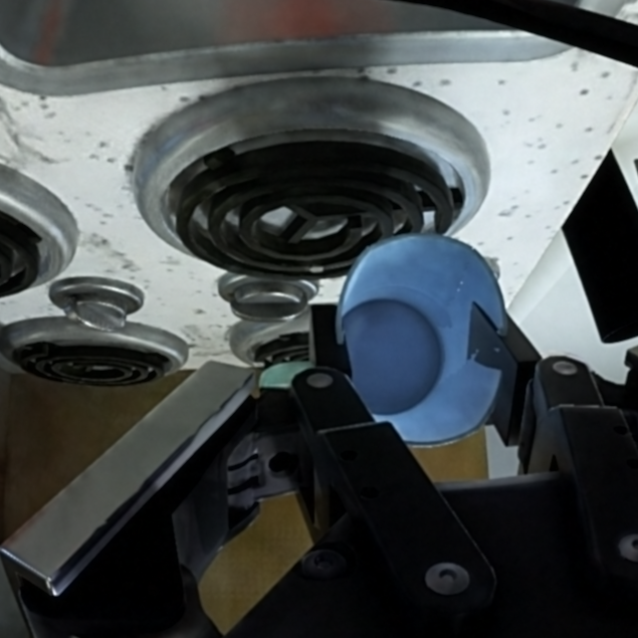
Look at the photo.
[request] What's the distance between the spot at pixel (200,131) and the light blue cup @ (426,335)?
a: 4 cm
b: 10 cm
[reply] b
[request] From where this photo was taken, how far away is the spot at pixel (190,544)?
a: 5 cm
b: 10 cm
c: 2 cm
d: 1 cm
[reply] b
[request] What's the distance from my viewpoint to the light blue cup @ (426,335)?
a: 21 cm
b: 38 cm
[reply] a
